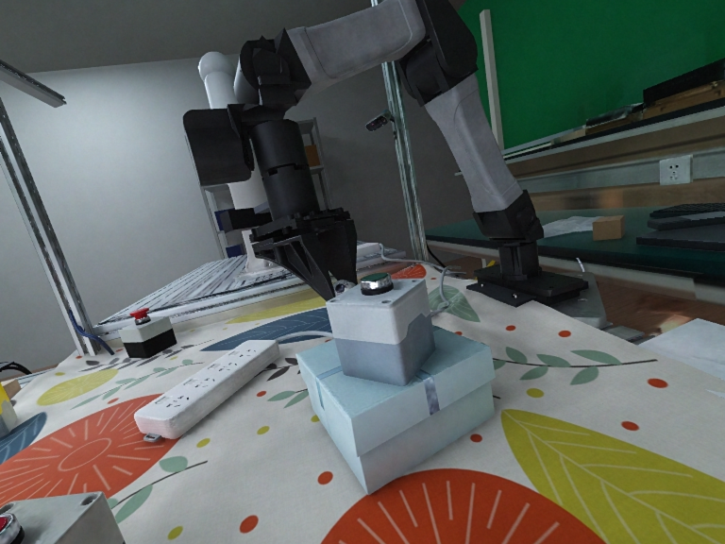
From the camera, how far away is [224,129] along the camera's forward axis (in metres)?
0.325

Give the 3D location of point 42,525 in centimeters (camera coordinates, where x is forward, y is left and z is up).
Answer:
(18.5, 18.5, -14.7)

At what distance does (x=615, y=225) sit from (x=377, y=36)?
784 millimetres

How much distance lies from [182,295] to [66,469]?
24.78 inches

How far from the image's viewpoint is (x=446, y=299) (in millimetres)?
635

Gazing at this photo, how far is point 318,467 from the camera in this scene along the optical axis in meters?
0.292

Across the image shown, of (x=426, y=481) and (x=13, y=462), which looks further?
(x=13, y=462)

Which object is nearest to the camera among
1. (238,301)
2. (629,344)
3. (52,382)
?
(629,344)

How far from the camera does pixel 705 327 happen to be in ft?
1.203

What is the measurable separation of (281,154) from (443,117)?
263 mm

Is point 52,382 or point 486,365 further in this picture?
point 52,382

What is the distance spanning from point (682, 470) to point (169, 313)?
91.6cm

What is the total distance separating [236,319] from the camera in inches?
32.49

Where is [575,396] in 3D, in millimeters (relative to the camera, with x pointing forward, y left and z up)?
(315, -211, -123)

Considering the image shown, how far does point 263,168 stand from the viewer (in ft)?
1.152

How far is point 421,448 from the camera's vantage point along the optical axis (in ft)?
0.897

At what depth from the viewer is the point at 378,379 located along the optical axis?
27.4cm
